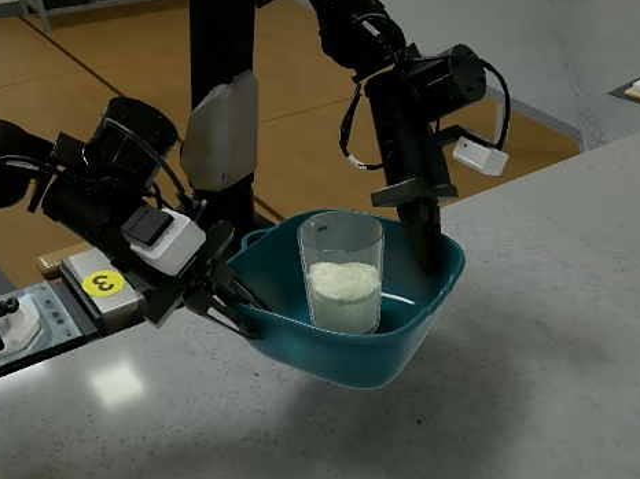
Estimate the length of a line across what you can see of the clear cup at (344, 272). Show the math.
True size ≈ 7.3 cm
Edge pixels: (303, 272), (381, 272)
Apparent size = 381 - 303 = 78 px
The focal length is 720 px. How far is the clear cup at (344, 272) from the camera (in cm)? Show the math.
Distance = focal length · true size / apparent size = 720 · 7.3 / 78 = 67.4 cm
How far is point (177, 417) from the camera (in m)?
0.729
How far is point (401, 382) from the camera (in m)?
0.778
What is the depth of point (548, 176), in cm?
118.0
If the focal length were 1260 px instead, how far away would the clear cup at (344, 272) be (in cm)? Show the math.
Distance = focal length · true size / apparent size = 1260 · 7.3 / 78 = 117.9 cm
